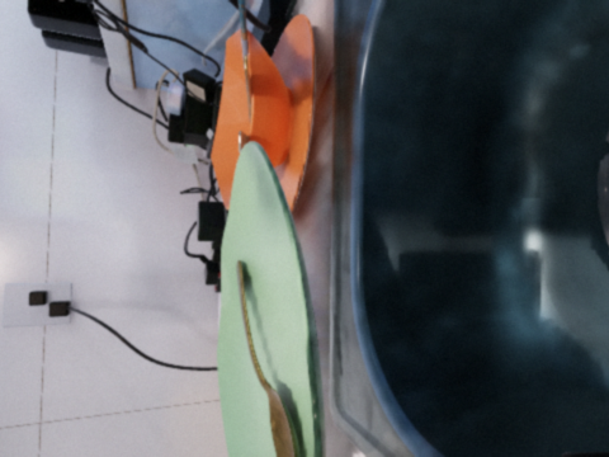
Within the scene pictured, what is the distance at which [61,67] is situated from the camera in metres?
0.959

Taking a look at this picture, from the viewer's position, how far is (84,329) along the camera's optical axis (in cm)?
95.3

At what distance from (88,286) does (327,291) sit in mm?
763

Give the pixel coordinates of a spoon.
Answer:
[287,437]

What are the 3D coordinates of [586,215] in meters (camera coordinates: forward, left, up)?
(0.329, -0.233, 0.011)

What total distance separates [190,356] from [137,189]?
1.358 feet

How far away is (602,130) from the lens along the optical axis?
31.9 centimetres

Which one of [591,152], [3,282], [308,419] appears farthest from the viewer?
[3,282]

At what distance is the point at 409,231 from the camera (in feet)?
1.139

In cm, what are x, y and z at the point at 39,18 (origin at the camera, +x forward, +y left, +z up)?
(71.9, 43.5, 34.7)

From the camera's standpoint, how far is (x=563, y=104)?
1.150ft

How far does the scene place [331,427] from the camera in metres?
0.369

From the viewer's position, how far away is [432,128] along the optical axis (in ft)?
1.167

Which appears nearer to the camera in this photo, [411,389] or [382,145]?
[411,389]

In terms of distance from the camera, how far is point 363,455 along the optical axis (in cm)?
31.2

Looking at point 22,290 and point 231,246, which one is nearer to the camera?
point 231,246

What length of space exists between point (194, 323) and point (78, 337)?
244mm

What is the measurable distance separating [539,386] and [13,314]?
986 mm
